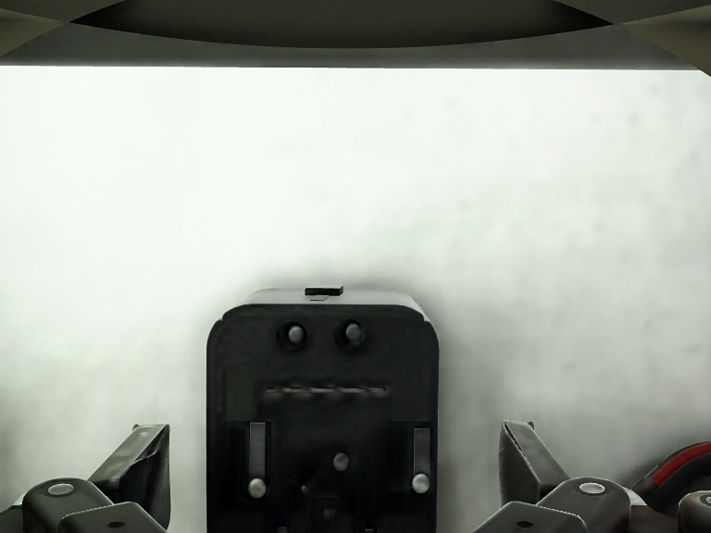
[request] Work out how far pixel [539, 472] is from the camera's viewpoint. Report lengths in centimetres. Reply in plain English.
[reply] The estimated depth of pixel [539, 472] from the camera is 14.9 cm.
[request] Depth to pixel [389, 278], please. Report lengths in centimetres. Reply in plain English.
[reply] Pixel [389, 278] is at a depth of 20.9 cm.
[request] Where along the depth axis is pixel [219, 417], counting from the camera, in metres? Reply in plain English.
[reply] Pixel [219, 417] appears at a camera distance of 0.170 m.
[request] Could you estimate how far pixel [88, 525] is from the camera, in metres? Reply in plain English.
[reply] Pixel [88, 525] appears at a camera distance of 0.110 m.
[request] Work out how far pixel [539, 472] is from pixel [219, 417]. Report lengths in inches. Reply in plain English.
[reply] Pixel [219, 417] lies at a distance from pixel [539, 472] of about 2.6 in.
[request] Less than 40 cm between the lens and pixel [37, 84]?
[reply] Yes
